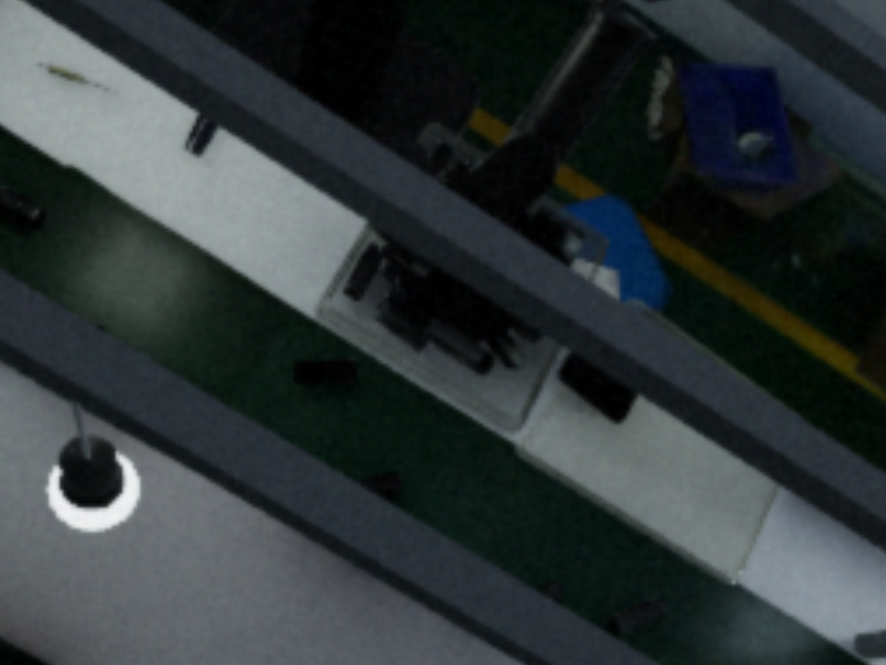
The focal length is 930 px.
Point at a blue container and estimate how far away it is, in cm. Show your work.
Location: (719, 106)
Edges: (713, 63), (742, 192)
Apparent size = sqrt((742 - 713)^2 + (192 - 63)^2) = 132 px
Physical size: about 35.1 cm
Depth = focal length * physical size / apparent size = 930 * 35.1 / 132 = 247.3 cm
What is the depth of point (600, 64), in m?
1.062
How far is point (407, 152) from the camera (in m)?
1.219
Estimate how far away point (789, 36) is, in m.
0.710
